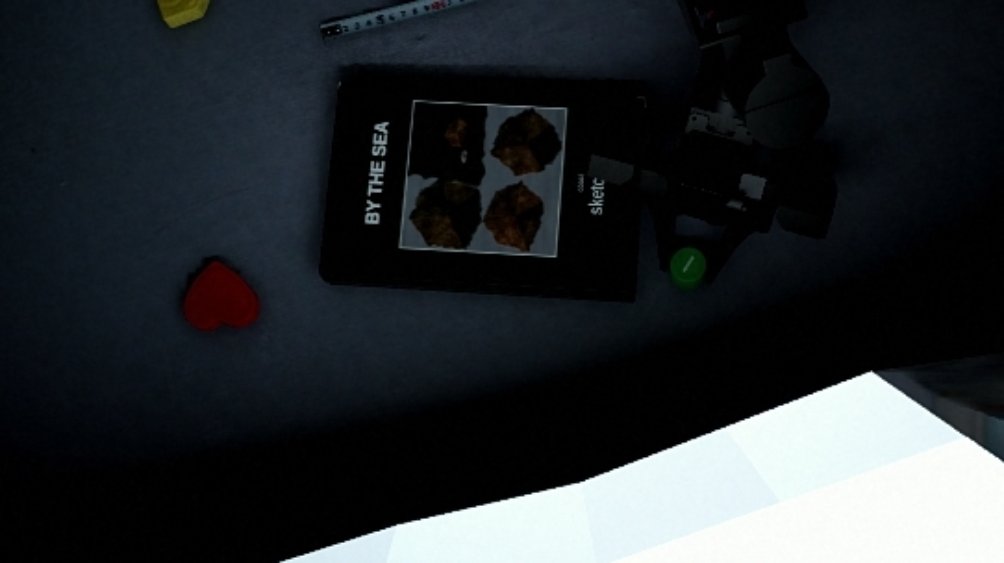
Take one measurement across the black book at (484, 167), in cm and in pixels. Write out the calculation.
Physical size ≈ 16.4 cm
Edges: (476, 292), (489, 90)
Size in pixels = √((489 - 476)² + (292 - 90)²) = 202 px
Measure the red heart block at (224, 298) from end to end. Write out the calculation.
Physical size ≈ 5.3 cm
Edges: (196, 327), (244, 279)
Size in pixels = √((244 - 196)² + (327 - 279)²) = 68 px
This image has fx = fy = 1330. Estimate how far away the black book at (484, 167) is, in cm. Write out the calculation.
Distance from the camera = focal length · physical size / size in pixels = 1330 · 16.4 / 202 = 108.0 cm
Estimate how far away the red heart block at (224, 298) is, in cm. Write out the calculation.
Distance from the camera = focal length · physical size / size in pixels = 1330 · 5.3 / 68 = 103.7 cm
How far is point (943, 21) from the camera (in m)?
1.09
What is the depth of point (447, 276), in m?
1.03
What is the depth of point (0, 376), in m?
1.07
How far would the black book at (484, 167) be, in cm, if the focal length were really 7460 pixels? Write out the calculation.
Distance from the camera = focal length · physical size / size in pixels = 7460 · 16.4 / 202 = 605.7 cm
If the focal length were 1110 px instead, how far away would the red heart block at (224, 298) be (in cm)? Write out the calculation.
Distance from the camera = focal length · physical size / size in pixels = 1110 · 5.3 / 68 = 86.5 cm
